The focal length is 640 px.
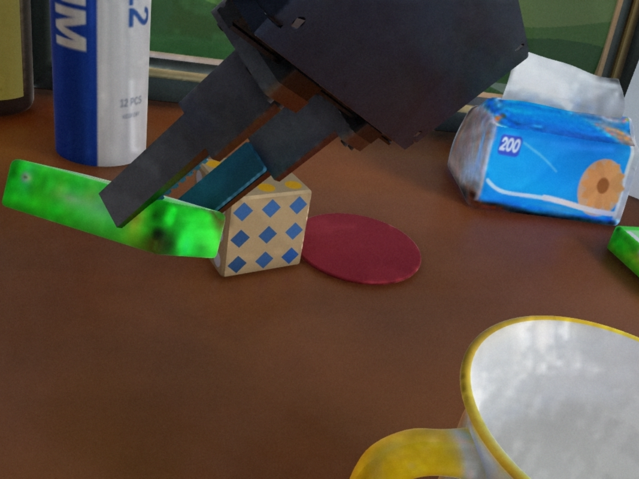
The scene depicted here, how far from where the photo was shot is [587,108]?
1.764ft

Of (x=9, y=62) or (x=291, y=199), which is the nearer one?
(x=291, y=199)

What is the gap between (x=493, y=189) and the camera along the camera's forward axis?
0.53 m

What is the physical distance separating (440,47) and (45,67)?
46.4 cm

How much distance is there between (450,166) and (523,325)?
0.37m

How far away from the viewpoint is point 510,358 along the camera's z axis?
0.23 m

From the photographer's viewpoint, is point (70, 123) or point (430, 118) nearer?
point (430, 118)

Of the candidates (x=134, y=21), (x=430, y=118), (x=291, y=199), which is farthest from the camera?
(x=134, y=21)

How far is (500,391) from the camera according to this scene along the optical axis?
242 millimetres

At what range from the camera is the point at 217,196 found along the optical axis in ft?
0.94

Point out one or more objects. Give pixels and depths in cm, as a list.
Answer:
- red round coaster [373, 248]: 44.3 cm
- blue tissue pack [590, 176]: 53.3 cm
- small green packet [49, 188]: 26.8 cm

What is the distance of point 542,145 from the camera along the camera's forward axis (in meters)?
0.52

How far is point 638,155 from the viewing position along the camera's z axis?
0.53 metres

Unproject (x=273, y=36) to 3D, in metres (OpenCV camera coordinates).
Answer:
(-0.013, -0.056, 0.175)

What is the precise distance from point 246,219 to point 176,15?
1.039ft

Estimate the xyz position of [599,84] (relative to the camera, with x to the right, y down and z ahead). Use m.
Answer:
(0.235, -0.131, 0.528)

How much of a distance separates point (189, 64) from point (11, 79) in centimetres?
15.9

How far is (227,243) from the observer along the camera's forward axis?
14.75 inches
